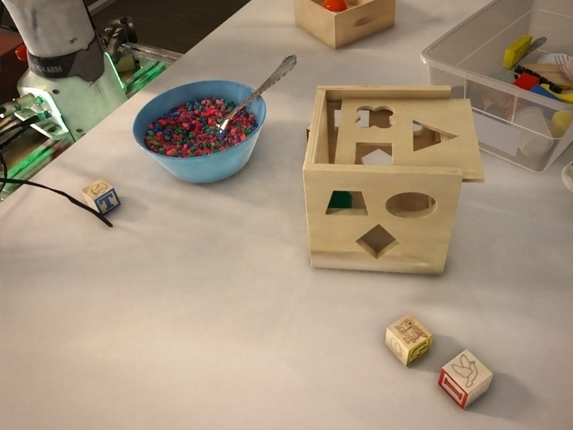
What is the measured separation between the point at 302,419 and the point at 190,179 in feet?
1.131

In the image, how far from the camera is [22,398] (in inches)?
19.09

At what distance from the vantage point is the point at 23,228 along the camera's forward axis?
0.648 metres

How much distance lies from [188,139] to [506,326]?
0.448 meters

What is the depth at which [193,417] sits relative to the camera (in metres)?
0.457

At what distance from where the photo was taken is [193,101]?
0.738 meters

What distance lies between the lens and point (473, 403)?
44.4 centimetres

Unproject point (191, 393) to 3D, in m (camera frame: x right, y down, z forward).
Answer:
(-0.088, 0.165, 0.474)

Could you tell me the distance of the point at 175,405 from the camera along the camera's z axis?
1.533ft

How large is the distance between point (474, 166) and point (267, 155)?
0.315 meters

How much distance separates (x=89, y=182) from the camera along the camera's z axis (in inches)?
27.57

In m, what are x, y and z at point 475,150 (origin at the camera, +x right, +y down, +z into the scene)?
(0.176, -0.060, 0.477)

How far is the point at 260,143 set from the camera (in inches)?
28.65

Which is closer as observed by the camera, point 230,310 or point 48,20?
point 230,310

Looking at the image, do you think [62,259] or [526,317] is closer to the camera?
[526,317]

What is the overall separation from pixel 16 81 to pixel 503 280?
1.022 m

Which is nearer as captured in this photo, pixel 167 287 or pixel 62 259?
pixel 167 287
